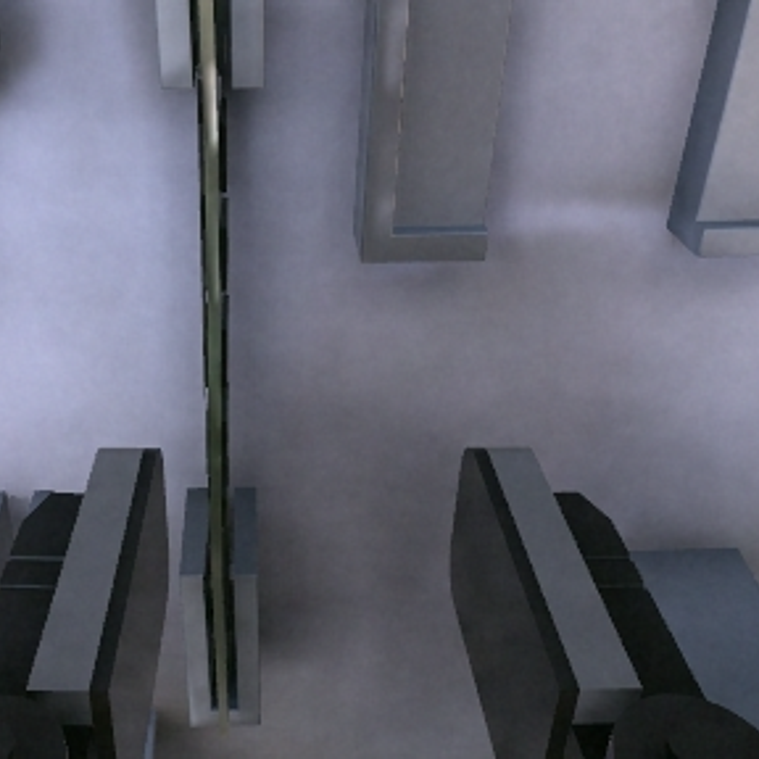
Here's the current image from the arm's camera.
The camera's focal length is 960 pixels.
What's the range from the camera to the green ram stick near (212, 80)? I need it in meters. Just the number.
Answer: 0.105
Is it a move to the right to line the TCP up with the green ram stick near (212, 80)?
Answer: no
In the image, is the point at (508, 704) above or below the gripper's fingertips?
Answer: below
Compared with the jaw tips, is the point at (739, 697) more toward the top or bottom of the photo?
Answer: bottom
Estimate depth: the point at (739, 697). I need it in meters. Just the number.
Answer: 0.152
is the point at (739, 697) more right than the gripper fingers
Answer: yes
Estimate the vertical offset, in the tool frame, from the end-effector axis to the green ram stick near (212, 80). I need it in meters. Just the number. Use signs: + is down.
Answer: -0.046
